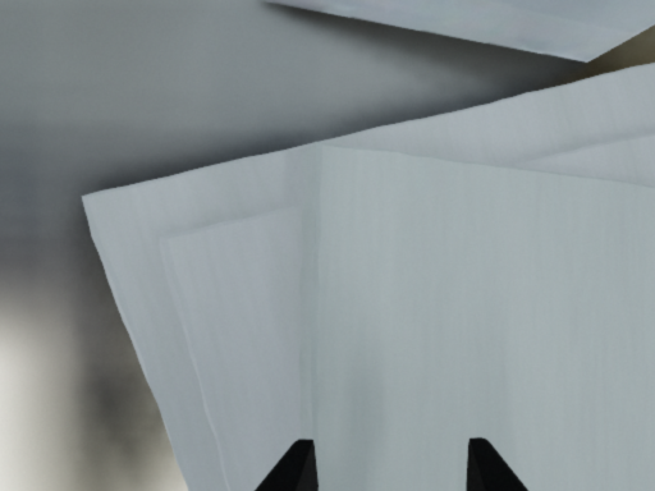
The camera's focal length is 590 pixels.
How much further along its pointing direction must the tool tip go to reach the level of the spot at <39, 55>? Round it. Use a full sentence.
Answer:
For the fingertips to be even with the spot at <39, 55>, the arm must advance 3 in.
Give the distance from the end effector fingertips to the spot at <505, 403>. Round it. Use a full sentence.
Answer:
The Euclidean distance from the gripper fingertips to the spot at <505, 403> is 2 in.
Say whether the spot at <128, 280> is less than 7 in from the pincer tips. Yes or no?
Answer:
Yes.
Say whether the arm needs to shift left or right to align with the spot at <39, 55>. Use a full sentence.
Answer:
Measured against the claw, the spot at <39, 55> lies left.
